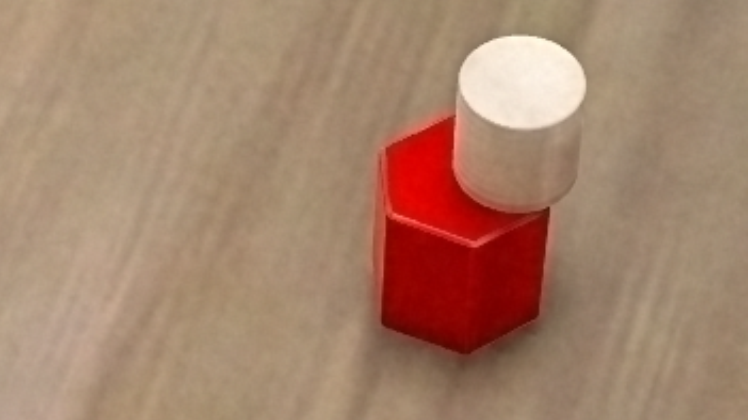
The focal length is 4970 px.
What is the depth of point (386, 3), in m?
1.228
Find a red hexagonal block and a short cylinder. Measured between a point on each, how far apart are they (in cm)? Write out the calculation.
Red hexagonal block: pixel (454, 259), depth ≈ 113.2 cm
Short cylinder: pixel (503, 124), depth ≈ 111.0 cm
Gap across the image ≈ 3.1 cm
Depth gap = 113.2 - 111.0 = 2.2 cm
Total distance = √(gap across the image² + depth gap²) = √(3.1² + 2.2²) = 3.8 cm
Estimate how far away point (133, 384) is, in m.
1.154
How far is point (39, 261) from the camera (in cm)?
117.8
